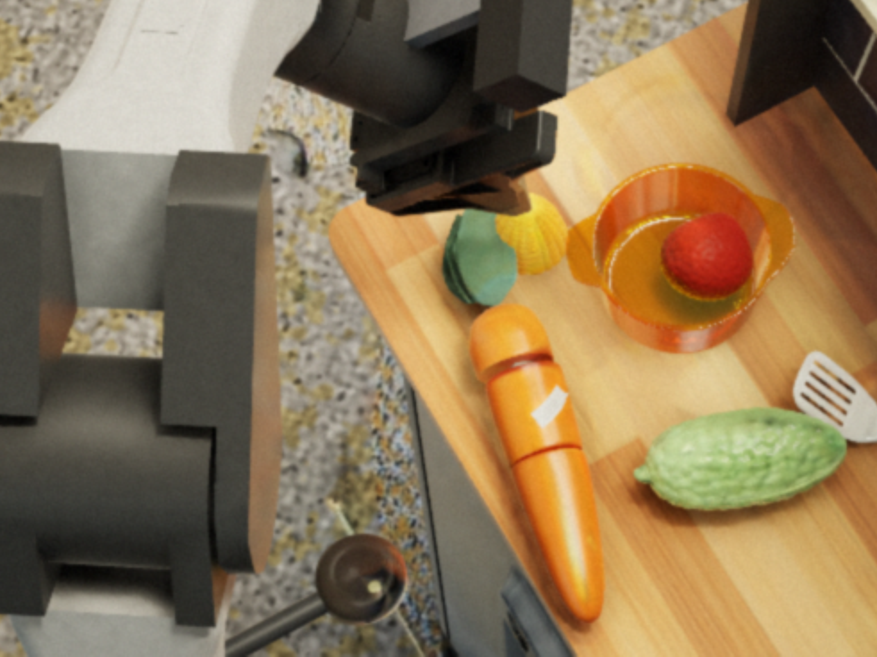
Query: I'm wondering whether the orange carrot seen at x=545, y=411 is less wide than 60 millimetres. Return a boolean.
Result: true
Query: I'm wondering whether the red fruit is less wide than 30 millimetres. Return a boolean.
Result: false
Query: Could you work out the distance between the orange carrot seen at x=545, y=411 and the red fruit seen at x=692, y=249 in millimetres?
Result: 101
